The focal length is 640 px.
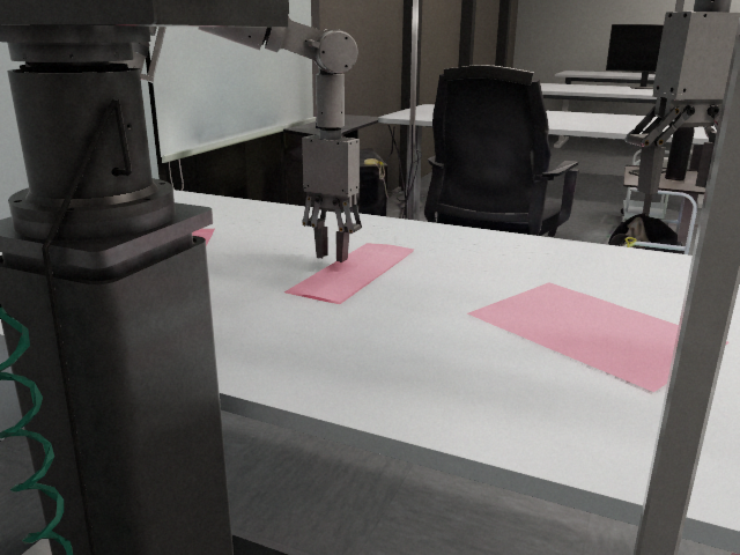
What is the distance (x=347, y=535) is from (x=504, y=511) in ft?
1.398

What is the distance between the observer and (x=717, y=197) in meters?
0.422

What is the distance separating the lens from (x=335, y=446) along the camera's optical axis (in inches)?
77.69

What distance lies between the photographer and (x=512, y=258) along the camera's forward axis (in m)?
1.223

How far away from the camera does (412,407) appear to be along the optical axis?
2.404 ft

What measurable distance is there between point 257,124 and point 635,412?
100.69 inches

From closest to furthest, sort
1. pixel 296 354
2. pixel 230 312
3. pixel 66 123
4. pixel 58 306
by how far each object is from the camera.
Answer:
pixel 66 123 < pixel 58 306 < pixel 296 354 < pixel 230 312

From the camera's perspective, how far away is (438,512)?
1.706 metres

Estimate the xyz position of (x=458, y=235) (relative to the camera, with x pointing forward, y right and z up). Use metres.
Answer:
(1.360, 0.187, 0.089)

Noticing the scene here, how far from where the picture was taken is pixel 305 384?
2.554 ft

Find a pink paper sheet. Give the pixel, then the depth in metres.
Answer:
(615, 338), 0.900 metres

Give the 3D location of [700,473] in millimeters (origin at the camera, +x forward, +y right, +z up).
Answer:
(627, 322, -191)

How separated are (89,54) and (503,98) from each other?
82.53 inches

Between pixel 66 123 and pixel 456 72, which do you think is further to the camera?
pixel 456 72

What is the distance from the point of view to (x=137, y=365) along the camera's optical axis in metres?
0.553

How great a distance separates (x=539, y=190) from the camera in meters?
2.490

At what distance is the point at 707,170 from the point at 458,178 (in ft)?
6.259

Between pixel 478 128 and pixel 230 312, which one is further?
pixel 478 128
